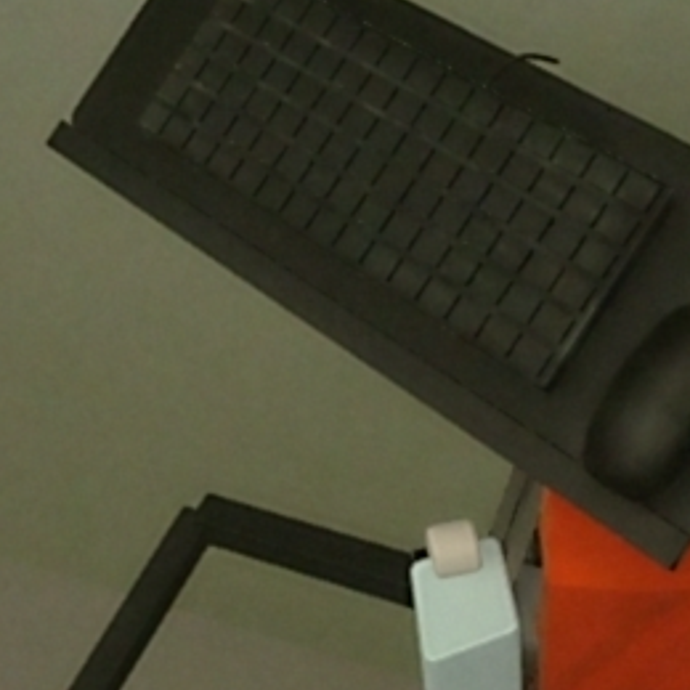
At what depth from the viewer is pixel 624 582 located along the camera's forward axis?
0.885 meters

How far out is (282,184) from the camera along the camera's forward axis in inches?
36.80

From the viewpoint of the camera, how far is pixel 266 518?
1010 mm

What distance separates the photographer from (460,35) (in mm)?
931

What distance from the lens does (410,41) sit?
3.103ft

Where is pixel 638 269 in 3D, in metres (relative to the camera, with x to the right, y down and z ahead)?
(0.152, -0.039, 0.843)

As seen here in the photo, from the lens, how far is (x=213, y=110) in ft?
3.189

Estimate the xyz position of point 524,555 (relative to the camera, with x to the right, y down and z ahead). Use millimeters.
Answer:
(127, 150, 1162)

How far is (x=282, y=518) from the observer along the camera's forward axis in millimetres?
1009

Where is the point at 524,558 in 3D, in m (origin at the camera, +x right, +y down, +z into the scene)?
(0.127, 0.152, 1.163)

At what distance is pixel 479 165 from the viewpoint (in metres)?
0.886

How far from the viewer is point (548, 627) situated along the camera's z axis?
36.19 inches

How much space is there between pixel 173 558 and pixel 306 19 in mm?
337

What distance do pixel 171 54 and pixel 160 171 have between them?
0.079 meters
